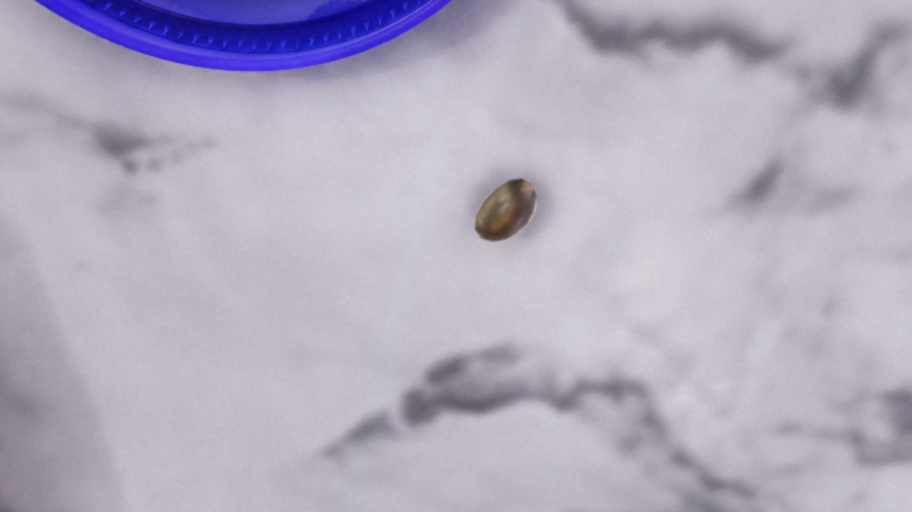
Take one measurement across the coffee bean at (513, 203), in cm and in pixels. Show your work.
Real size ≈ 1.1 cm
Opposite edges: (480, 237), (532, 185)
Size in pixels = √((532 - 480)² + (237 - 185)²) = 74 px
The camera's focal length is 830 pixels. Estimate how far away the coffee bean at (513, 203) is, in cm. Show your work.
Depth = focal length · real size / size in pixels = 830 · 1.1 / 74 = 12.3 cm
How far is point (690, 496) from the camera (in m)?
0.146
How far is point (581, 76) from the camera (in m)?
0.118
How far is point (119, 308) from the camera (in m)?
0.133
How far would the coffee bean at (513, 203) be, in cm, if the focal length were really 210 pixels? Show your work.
Depth = focal length · real size / size in pixels = 210 · 1.1 / 74 = 3.1 cm
